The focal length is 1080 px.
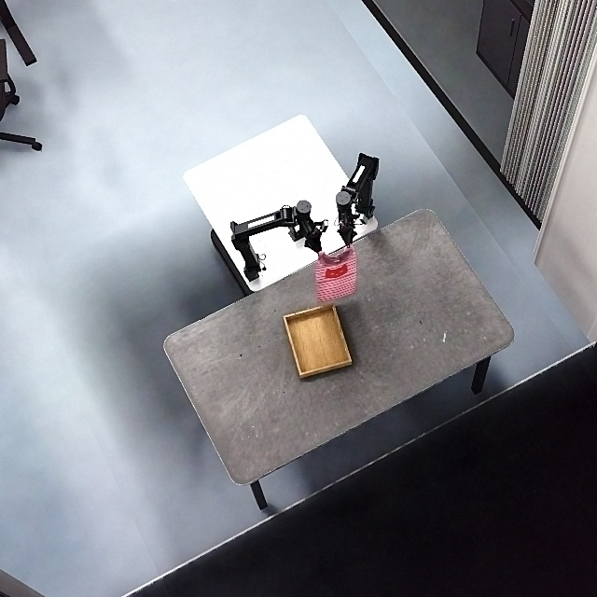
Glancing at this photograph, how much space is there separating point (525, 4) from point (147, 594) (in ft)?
11.38

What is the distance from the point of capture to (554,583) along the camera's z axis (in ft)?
16.28

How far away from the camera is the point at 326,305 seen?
4752 mm

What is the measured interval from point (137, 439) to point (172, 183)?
4.869 feet

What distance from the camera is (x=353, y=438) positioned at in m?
5.31

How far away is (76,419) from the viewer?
5.44m

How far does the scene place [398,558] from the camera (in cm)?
505.1

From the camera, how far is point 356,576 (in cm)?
502.7

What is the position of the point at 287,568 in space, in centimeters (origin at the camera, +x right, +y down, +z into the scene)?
(-5.0, 127.0, 506.3)

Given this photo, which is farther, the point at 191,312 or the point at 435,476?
the point at 191,312

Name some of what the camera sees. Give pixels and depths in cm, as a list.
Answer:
- box [319, 326]: 475.1 cm

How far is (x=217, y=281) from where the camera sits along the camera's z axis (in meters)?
5.72

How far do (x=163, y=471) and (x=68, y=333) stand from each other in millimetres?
927

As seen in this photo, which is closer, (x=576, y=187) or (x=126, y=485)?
(x=576, y=187)

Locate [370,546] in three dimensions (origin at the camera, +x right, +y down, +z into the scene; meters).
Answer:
(0.341, 1.169, 5.083)

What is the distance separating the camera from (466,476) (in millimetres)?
5196

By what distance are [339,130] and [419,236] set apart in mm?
1374

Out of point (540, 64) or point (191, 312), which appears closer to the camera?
point (540, 64)
